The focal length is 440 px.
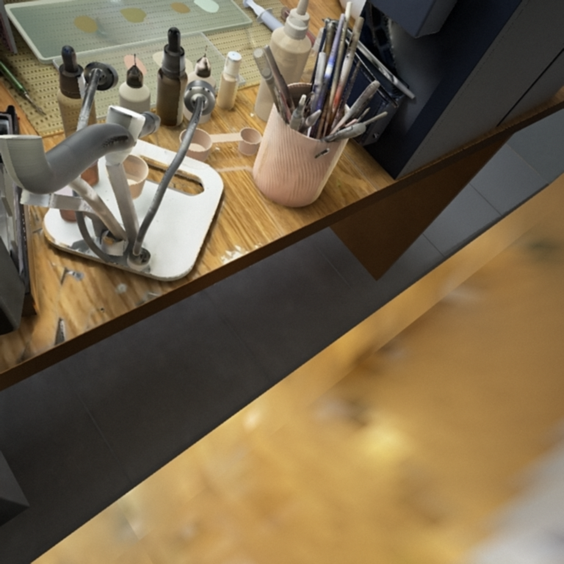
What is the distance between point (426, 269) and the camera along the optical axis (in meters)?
1.513

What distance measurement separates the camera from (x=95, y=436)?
0.996 m

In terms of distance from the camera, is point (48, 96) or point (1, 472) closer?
point (48, 96)

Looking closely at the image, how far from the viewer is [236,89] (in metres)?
0.506

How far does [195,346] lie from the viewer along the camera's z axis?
116.1 cm

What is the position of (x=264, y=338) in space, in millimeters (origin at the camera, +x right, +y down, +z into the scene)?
(-47, 157, 1224)

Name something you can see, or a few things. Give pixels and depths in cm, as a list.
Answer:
- white lamp stand (178, 219): 42.2 cm
- double scoop (202, 149): 48.4 cm
- pink ribbed tool cup (296, 178): 44.1 cm

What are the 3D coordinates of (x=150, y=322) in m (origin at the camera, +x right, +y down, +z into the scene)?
(-0.342, 0.104, 1.160)

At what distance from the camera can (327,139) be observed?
399 millimetres

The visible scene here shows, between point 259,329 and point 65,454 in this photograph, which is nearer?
point 65,454

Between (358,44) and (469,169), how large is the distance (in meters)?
0.643

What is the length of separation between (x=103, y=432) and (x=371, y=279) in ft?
2.887

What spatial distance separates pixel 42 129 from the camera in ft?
1.432

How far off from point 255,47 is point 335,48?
221mm

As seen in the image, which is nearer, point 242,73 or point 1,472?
point 242,73

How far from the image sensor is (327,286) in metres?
1.368

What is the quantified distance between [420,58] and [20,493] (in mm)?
970

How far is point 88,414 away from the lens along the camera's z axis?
1.013 meters
